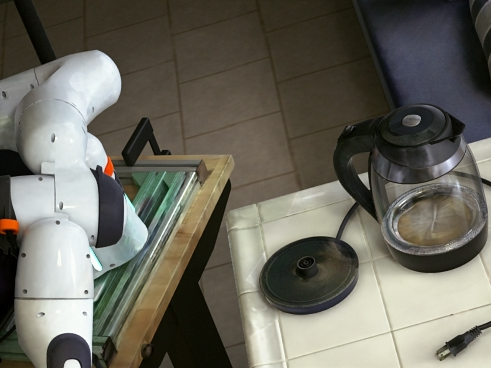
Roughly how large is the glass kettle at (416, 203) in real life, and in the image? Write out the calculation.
True span ≈ 24.6 cm
Opposite edges: (389, 112), (437, 272)
Apparent span = √((437 − 389)² + (272 − 112)²) = 167 px
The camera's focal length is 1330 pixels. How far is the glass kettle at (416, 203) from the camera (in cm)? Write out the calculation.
Distance from the camera = focal length × true span ÷ apparent span = 1330 × 24.6 ÷ 167 = 195.9 cm
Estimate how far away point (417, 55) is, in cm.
324.4
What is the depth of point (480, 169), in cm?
208.0
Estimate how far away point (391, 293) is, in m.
1.922
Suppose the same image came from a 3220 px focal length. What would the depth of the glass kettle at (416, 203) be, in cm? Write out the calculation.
Distance from the camera = focal length × true span ÷ apparent span = 3220 × 24.6 ÷ 167 = 474.3 cm
